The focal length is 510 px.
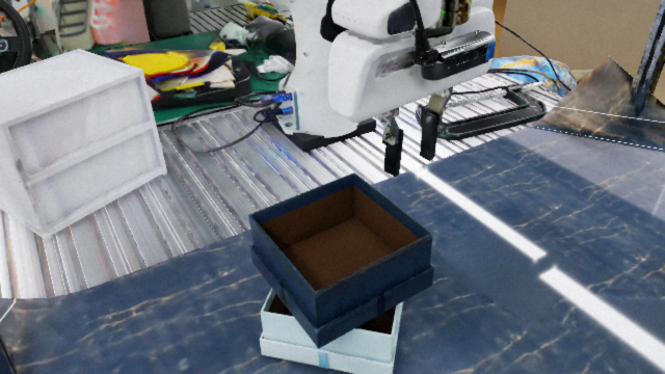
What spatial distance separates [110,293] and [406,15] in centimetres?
52.6

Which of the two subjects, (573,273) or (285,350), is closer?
(285,350)

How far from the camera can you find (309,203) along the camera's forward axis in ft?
2.001

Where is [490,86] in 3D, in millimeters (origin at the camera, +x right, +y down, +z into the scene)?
(387, -245, 1246)

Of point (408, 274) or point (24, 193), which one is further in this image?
point (24, 193)

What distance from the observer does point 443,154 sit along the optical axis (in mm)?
981

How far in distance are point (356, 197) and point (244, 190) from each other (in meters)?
0.318

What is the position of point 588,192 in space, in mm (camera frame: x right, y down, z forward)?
(435, 10, 866)

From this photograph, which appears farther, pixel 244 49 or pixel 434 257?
pixel 244 49

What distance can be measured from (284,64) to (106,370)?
1.017 meters

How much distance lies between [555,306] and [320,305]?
0.346 meters

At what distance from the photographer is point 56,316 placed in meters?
0.647

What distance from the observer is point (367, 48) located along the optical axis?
43.2cm

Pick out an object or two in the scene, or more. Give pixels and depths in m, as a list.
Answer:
- dark blue box [323,255]: 0.612 m
- light blue box [382,368]: 0.555 m
- dark blue container [363,313]: 0.522 m

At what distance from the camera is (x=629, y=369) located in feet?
1.896

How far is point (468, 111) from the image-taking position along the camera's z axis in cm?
113.3

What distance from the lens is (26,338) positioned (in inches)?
24.09

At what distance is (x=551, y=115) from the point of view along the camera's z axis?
1070mm
